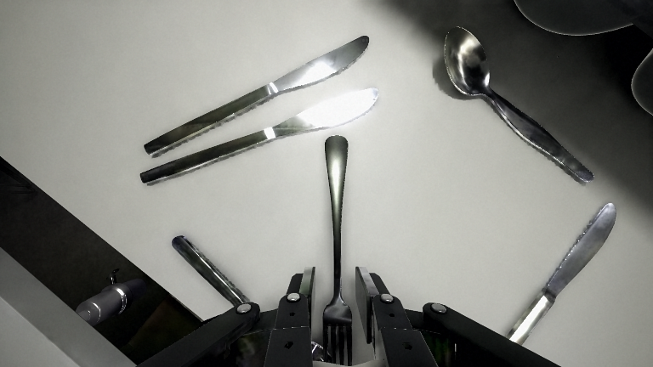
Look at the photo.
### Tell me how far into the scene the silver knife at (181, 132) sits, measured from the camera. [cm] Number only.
17.0

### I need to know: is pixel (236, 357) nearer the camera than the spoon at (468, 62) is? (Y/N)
Y

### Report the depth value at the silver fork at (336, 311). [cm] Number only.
16.4

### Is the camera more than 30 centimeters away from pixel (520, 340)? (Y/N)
N

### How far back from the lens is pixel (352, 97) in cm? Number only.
17.1

